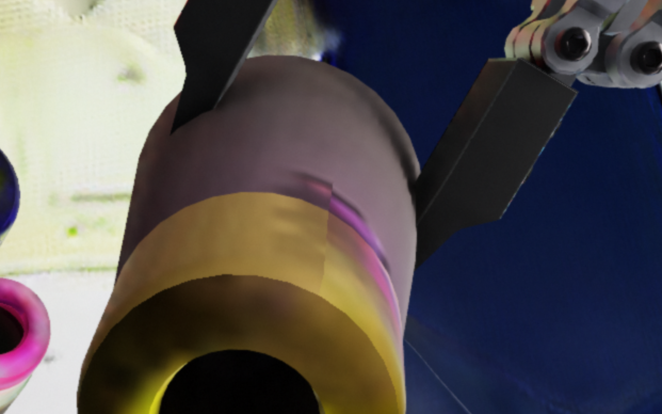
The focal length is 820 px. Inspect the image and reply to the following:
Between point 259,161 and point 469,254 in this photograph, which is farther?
point 469,254

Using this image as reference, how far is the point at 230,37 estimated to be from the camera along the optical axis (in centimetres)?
13.8

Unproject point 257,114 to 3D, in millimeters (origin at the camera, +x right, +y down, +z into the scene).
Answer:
(-12, -15, 131)

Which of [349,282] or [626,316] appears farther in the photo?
[626,316]

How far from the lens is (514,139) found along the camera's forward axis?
0.144 m

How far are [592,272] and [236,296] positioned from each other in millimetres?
570

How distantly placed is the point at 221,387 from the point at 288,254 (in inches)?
1.63

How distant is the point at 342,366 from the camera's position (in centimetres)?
7.4

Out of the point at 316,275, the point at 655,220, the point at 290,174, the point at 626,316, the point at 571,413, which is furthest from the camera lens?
the point at 655,220

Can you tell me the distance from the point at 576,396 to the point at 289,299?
1.708 ft

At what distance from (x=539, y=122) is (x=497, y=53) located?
510 millimetres

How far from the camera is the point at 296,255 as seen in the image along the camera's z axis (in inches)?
3.12

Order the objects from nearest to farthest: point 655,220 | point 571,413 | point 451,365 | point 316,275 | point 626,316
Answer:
1. point 316,275
2. point 451,365
3. point 571,413
4. point 626,316
5. point 655,220

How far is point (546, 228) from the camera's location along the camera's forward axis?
0.595 m

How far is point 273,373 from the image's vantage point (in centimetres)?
12.3

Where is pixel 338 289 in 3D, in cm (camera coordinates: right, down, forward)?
(0.1, 0.8, 7.7)

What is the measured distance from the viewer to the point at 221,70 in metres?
0.139

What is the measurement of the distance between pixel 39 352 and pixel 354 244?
13.3 centimetres

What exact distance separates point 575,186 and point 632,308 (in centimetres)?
10.0

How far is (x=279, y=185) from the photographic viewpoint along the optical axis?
0.329 feet

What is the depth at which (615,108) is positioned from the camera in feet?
2.284

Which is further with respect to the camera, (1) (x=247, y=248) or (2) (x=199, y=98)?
(2) (x=199, y=98)

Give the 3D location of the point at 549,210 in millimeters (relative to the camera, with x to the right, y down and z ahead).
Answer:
(159, 3, 604)
